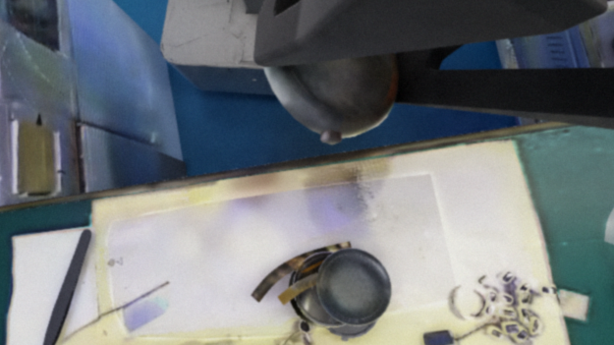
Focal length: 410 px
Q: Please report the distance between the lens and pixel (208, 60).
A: ~85.6 cm.
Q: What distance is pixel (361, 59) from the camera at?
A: ~11.9 cm.
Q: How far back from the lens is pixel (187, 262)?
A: ~31.3 cm.
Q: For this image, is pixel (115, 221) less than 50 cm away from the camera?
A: Yes.
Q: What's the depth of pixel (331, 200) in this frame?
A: ~31.1 cm.
